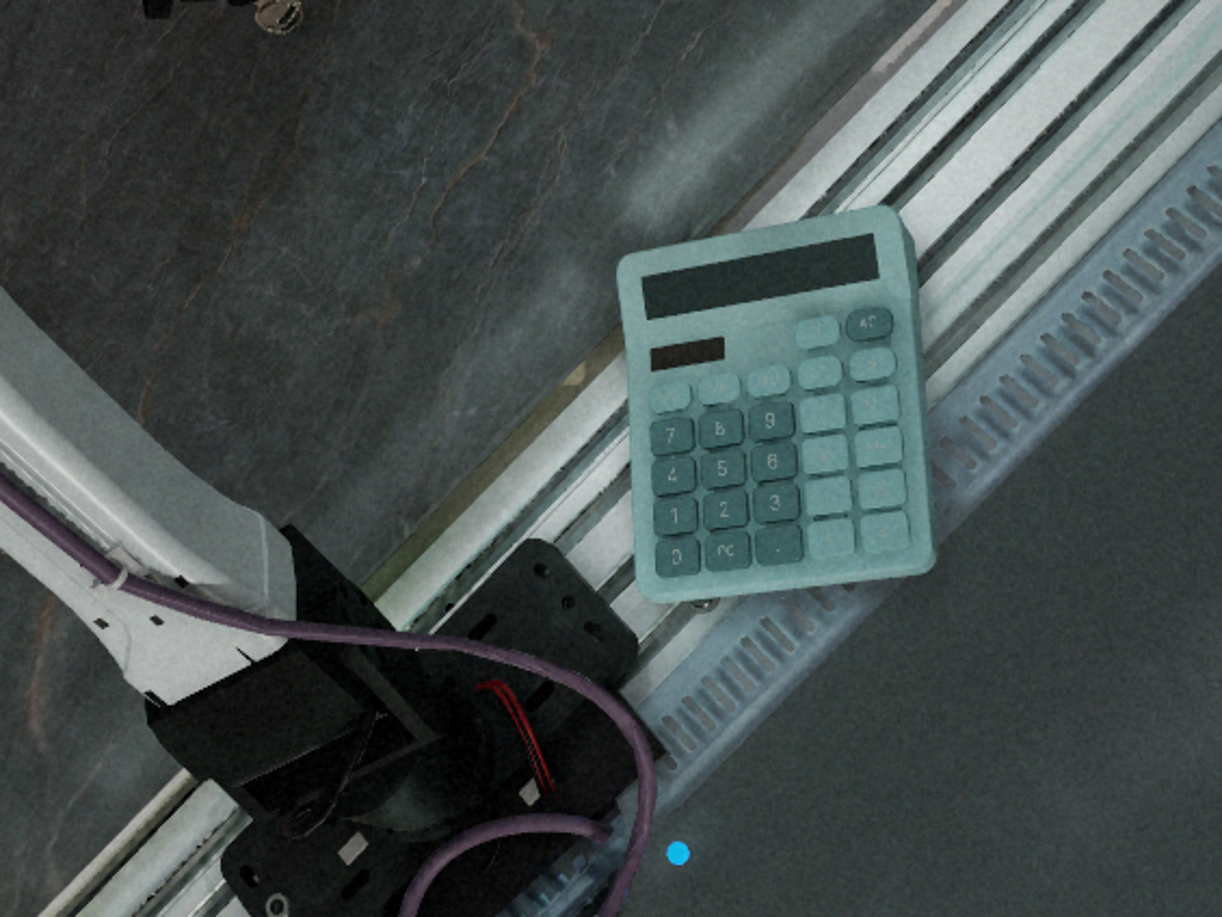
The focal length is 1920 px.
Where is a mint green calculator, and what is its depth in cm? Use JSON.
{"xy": [768, 336], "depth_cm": 76.7}
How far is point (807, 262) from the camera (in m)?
0.76
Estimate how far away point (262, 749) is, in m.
0.69
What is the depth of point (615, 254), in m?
0.83
